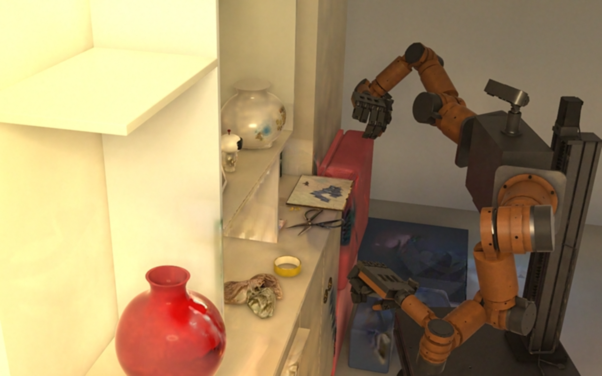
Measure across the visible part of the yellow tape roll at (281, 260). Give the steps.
Physical span ≈ 7.9 cm
Edges: (273, 266), (300, 266)
Span in the image = 300 - 273 = 27 px
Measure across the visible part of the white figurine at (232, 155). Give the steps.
Physical span ≈ 10.3 cm
Edges: (232, 134), (232, 171)
Span in the image = 171 - 134 = 37 px
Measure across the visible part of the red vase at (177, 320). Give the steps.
Physical span ≈ 21.0 cm
Edges: (118, 320), (223, 320)
Span in the image = 223 - 118 = 105 px
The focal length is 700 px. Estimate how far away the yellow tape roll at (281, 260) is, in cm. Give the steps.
Distance from the camera = focal length · physical span / span in the image = 700 · 7.9 / 27 = 204.8 cm
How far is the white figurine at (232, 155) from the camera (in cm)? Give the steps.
Distance from the camera = focal length · physical span / span in the image = 700 · 10.3 / 37 = 194.9 cm
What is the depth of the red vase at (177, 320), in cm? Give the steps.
Distance from the camera = focal length · physical span / span in the image = 700 · 21.0 / 105 = 140.0 cm
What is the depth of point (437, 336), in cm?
184.9
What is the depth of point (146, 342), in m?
1.351
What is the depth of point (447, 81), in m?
2.835
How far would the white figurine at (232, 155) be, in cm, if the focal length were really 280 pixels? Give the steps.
Distance from the camera = focal length · physical span / span in the image = 280 · 10.3 / 37 = 77.9 cm
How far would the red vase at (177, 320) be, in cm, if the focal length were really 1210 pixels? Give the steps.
Distance from the camera = focal length · physical span / span in the image = 1210 · 21.0 / 105 = 242.0 cm
